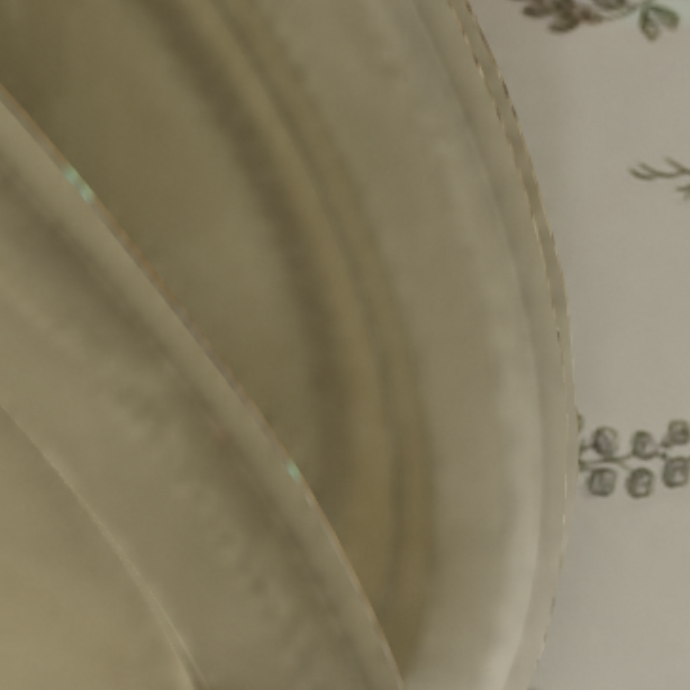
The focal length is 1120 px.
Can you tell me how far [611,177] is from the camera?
0.198m

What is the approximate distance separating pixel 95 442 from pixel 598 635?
140mm

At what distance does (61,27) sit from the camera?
0.133 m

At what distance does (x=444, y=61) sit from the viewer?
0.104 m

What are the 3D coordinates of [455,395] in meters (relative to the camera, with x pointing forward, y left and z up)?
(0.120, -0.012, -0.005)

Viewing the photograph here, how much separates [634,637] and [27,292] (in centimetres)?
15.1

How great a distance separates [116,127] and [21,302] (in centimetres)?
7.2

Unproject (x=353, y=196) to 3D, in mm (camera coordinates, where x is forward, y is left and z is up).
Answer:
(112, -1, 15)

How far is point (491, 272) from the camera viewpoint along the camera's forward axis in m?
0.112

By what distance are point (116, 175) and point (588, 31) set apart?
0.096 m

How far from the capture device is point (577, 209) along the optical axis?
0.199 m

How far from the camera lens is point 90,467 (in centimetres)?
7.8

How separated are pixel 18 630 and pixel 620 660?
0.110m

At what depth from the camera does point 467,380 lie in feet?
0.390

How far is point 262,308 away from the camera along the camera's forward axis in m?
0.146

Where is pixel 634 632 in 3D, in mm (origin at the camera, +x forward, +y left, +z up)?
(192, -51, -51)

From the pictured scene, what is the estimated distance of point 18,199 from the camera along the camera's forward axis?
68 mm
